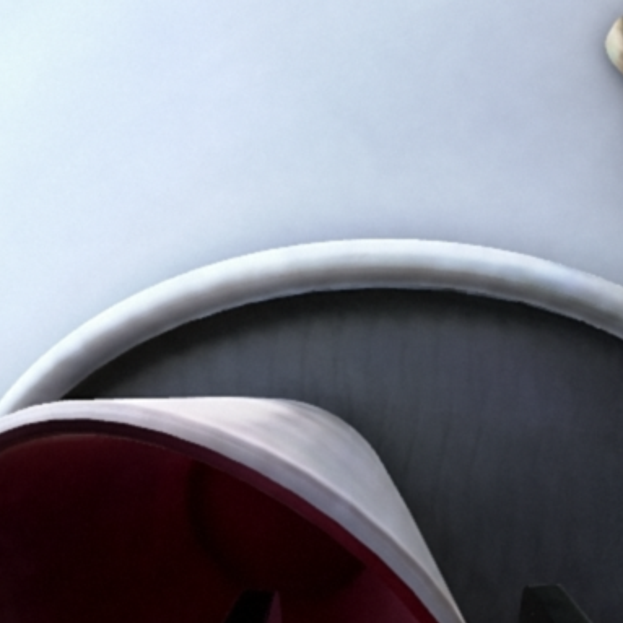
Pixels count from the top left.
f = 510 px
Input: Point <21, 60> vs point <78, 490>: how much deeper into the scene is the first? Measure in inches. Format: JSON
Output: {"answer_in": 5.0}
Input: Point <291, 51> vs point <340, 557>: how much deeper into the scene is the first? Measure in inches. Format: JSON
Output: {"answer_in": 1.9}
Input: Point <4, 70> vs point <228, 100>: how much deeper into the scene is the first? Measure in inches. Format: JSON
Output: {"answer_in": 1.2}
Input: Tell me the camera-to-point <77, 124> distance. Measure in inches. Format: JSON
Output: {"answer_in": 8.3}
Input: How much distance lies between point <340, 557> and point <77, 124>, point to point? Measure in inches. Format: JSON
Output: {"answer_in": 8.2}
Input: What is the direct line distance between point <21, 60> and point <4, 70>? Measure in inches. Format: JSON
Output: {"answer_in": 0.5}
